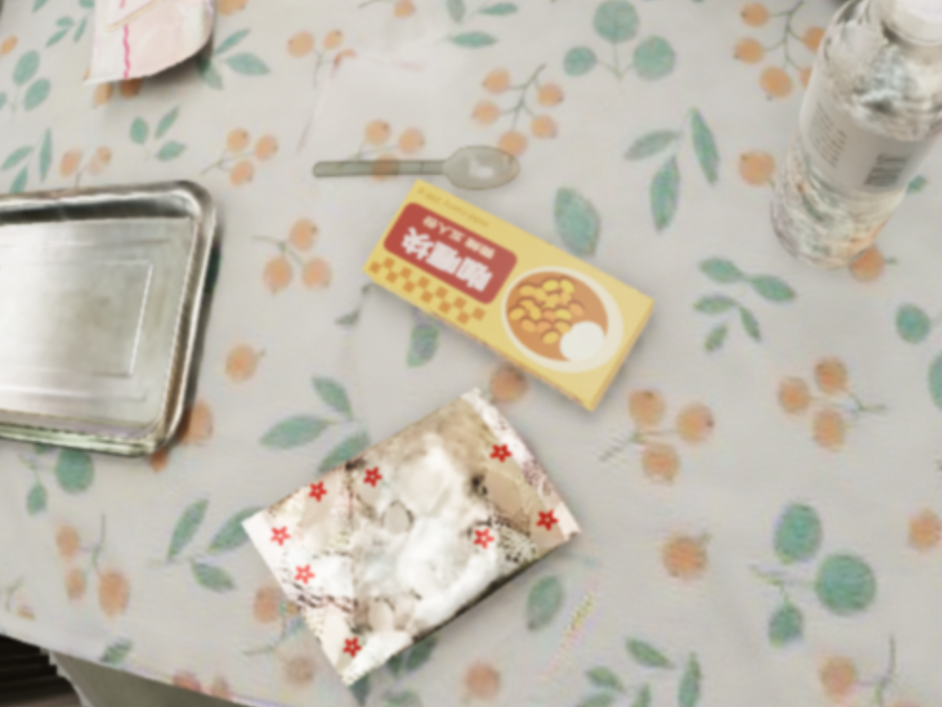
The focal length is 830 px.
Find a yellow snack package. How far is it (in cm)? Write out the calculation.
Position in the image: (496, 280)
Opposite edges: (477, 341), (538, 237)
Size in the image = √((538 − 477)² + (341 − 237)²) = 121 px
Actual size ≈ 6.6 cm
Depth = focal length × actual size / size in the image = 830 × 6.6 / 121 = 45.3 cm
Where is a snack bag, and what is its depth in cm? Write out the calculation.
Position in the image: (430, 561)
Opposite edges: (294, 605), (529, 453)
Size in the image = √((529 − 294)² + (605 − 453)²) = 280 px
Actual size ≈ 14.8 cm
Depth = focal length × actual size / size in the image = 830 × 14.8 / 280 = 43.9 cm
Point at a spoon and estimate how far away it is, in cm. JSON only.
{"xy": [458, 171], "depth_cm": 47.3}
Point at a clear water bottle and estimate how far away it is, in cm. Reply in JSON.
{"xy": [842, 152], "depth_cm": 28.6}
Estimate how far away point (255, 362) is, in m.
0.50
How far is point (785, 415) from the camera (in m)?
0.40
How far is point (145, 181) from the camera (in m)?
0.55
